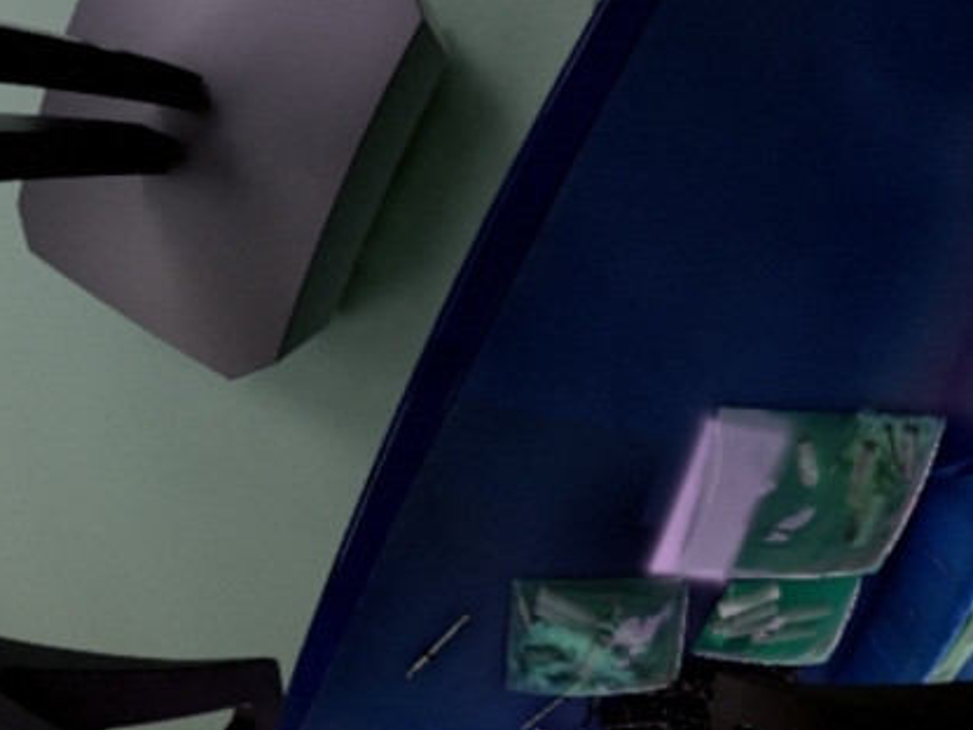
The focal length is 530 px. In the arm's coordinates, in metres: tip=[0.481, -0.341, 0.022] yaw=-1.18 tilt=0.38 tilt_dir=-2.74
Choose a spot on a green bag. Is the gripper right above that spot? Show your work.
Green bag: at (546, 616)
Going straight down, the gripper lands at: (503, 531)
Error right in the picture ≈ 0.014 m
Error up in the picture ≈ -0.031 m
Picture right, in the arm's axes = (cos(yaw), sin(yaw)) = (cos(-1.18), sin(-1.18)) = (0.381, -0.925)
Picture up, in the arm's axes = (-sin(yaw), cos(yaw)) = (0.925, 0.381)
Move = error right × picture right + error up × picture up = 0.014 × (0.381, -0.925) + (-0.031) × (0.925, 0.381) = (-0.023, -0.025) m
New position = tip + move = (0.481, -0.341) + (-0.023, -0.025) = (0.458, -0.366) m
Distance to move = √((-0.023)² + (-0.025)²) = 0.034 m
Lined up (within 0.02 m)? 0.034 ≥ 0.02, so no
